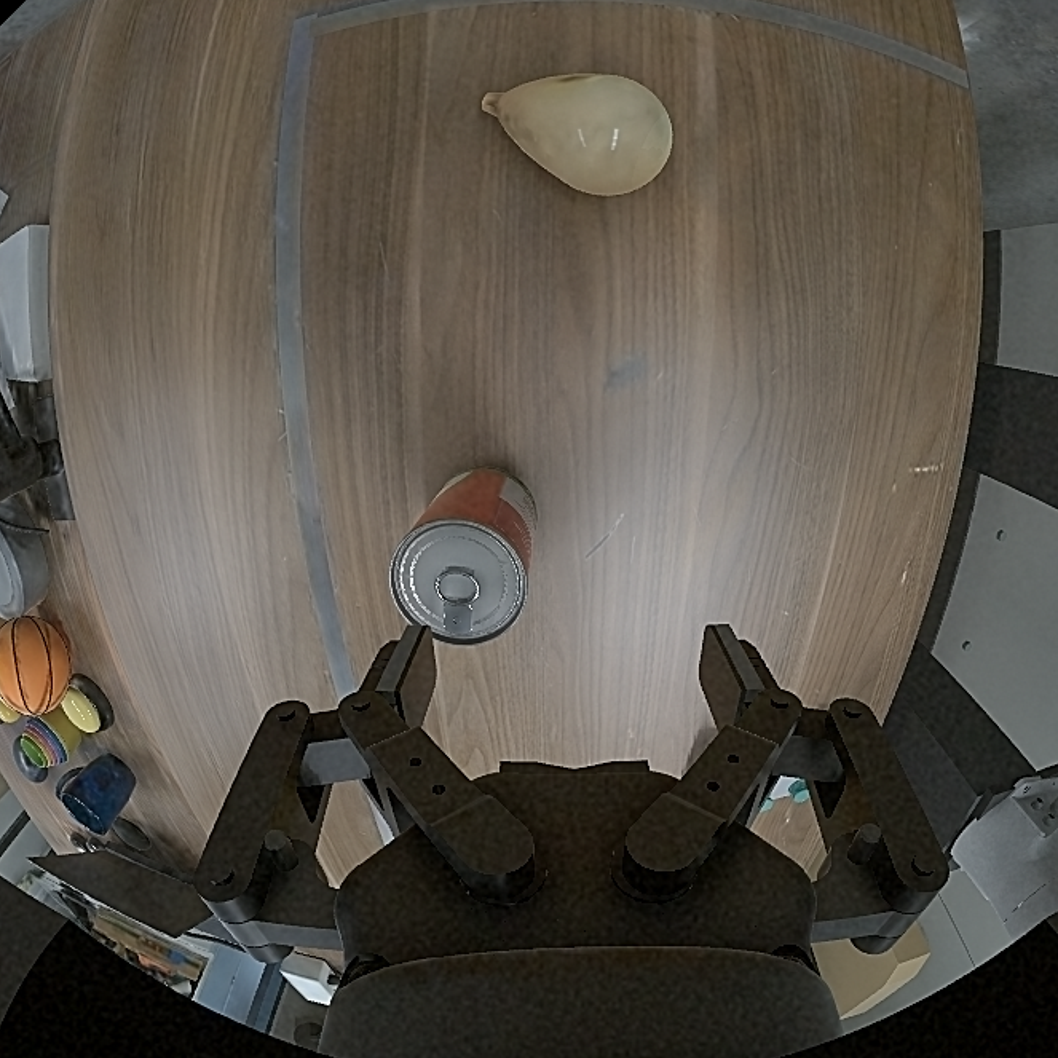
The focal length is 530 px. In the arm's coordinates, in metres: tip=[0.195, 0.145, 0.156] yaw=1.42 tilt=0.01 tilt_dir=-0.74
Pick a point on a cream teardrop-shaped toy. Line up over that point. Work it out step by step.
Cream teardrop-shaped toy: at (548, 120)
Spot straight below the gripper: (564, 492)
Error right in the image: about -0.008 m
Error up in the image: about 0.207 m
Image right, in the arm's axes = (cos(yaw), sin(yaw)) = (cos(1.42), sin(1.42)) = (0.150, 0.989)
Image up, in the arm's axes = (-sin(yaw), cos(yaw)) = (-0.989, 0.150)
Move = error right * image right + error up * image up = -0.008 * (0.150, 0.989) + 0.207 * (-0.989, 0.150) = (-0.206, 0.023) m
Target = tip + move = (0.195, 0.145) + (-0.206, 0.023) = (-0.011, 0.168) m
Length of the move = sqrt((-0.206)^2 + 0.023^2) = 0.207 m
Already lined up (within 0.02 m)? 0.207 >= 0.02, so no
